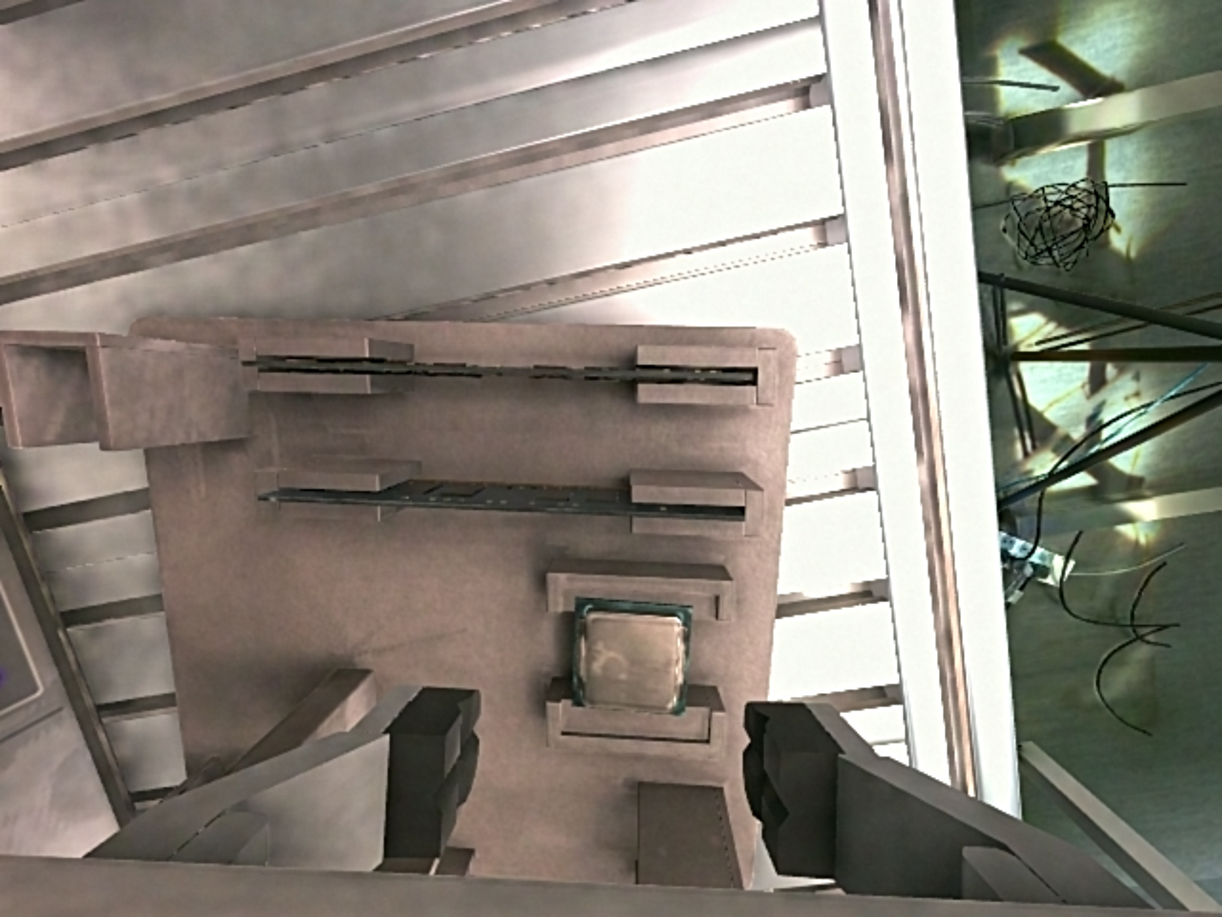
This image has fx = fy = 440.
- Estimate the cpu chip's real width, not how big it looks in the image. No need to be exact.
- About 4 cm.
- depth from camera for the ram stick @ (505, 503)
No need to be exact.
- About 12 cm.
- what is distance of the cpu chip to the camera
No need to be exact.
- About 14 cm.
